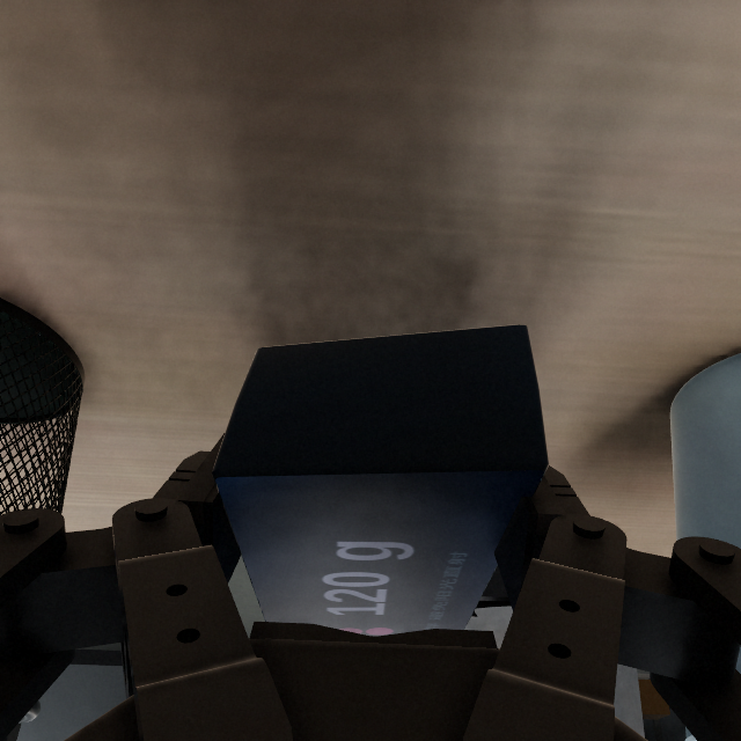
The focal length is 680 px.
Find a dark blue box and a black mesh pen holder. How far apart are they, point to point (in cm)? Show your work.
Dark blue box: at (398, 508), depth ≈ 12.5 cm
Black mesh pen holder: at (50, 371), depth ≈ 21.9 cm
Difference across the image ≈ 11.2 cm
Depth difference = 21.9 − 12.5 = 9.4 cm
Straight-line distance = √(difference across the image² + depth difference²) = √(11.2² + 9.4²) = 14.6 cm
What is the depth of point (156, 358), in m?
0.215
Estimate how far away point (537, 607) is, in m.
0.081
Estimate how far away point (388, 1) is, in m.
0.119
